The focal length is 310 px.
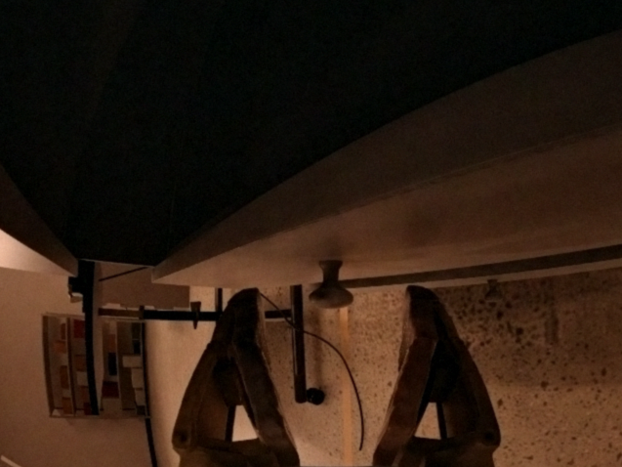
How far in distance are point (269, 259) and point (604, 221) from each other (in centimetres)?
14.8

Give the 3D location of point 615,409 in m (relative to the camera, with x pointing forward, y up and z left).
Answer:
(0.253, -0.273, -0.476)

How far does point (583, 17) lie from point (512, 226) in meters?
0.156

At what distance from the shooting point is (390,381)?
2.116ft

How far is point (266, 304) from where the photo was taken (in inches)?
45.54

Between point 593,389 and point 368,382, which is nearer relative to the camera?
point 593,389

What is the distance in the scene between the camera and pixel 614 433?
0.782 feet

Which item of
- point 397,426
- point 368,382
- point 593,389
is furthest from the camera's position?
point 368,382

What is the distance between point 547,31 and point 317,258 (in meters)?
0.193

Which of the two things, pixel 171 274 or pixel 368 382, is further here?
pixel 368 382

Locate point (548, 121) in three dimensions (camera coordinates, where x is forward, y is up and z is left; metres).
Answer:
(0.037, 0.019, -0.037)

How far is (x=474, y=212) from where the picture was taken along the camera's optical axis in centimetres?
7.1

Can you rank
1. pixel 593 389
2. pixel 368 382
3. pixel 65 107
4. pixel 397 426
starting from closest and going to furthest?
pixel 397 426
pixel 65 107
pixel 593 389
pixel 368 382

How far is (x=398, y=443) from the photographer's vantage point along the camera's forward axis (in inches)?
2.81

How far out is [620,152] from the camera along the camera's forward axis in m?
0.032

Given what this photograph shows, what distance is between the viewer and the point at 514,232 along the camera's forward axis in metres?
0.090

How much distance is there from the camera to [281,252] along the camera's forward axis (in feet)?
0.442

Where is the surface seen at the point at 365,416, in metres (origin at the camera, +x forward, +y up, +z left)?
(0.682, -0.466, -0.134)

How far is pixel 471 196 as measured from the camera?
0.060 meters

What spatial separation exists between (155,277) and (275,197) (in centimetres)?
29.4

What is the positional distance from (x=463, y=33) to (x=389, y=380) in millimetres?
688

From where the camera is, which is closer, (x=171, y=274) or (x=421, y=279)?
(x=171, y=274)
